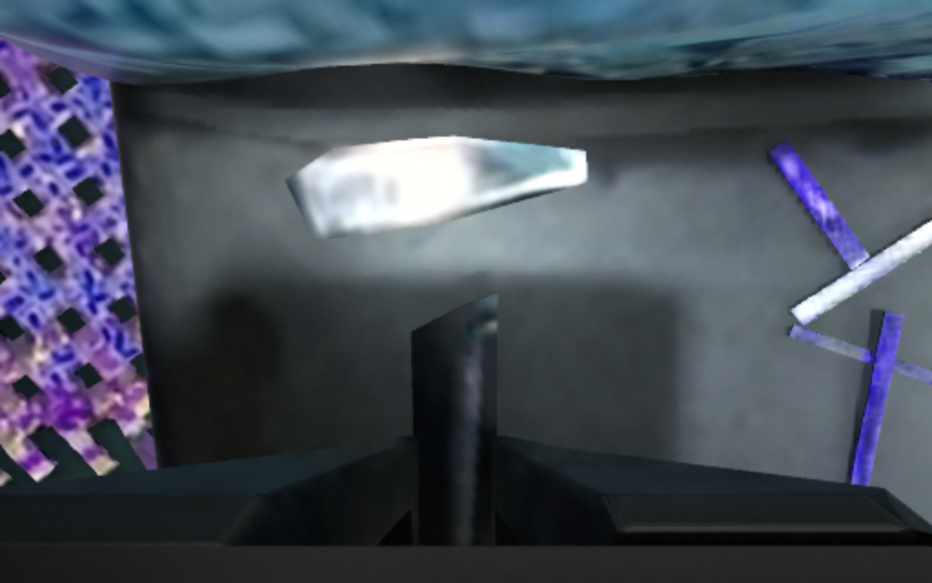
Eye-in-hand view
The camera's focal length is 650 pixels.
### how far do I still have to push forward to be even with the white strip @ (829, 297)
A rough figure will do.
I'd say 0.03 meters.

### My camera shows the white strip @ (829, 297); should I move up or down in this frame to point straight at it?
Direction: up.

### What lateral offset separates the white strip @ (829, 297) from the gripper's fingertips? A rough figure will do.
Around 0.08 meters to the right.

